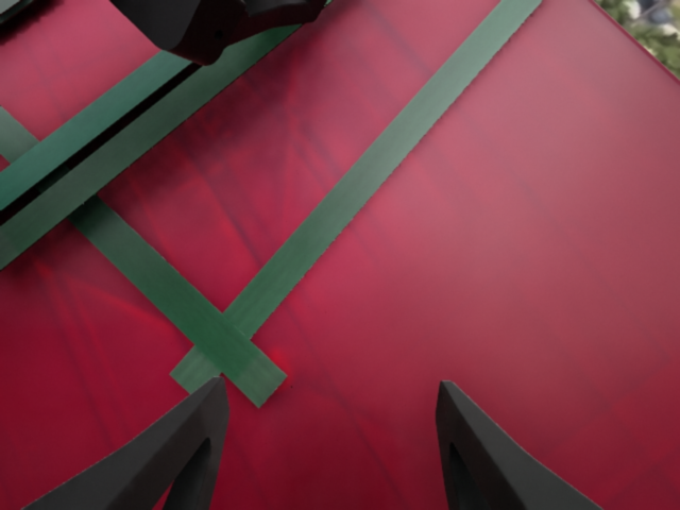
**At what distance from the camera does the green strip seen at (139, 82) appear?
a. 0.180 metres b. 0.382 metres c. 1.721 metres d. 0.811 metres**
a

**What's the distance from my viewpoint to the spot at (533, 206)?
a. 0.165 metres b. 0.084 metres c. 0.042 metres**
a

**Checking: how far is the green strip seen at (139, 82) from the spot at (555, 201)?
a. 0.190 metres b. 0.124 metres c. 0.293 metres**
a

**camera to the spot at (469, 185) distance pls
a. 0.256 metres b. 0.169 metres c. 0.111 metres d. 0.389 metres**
b

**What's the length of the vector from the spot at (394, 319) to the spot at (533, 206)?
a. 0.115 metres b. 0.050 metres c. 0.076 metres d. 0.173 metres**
c

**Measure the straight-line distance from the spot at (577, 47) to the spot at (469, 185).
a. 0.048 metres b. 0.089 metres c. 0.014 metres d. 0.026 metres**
b

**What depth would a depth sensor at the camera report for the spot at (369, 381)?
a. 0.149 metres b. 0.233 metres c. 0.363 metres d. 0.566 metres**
a

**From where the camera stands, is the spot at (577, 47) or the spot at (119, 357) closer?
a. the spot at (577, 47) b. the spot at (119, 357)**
b

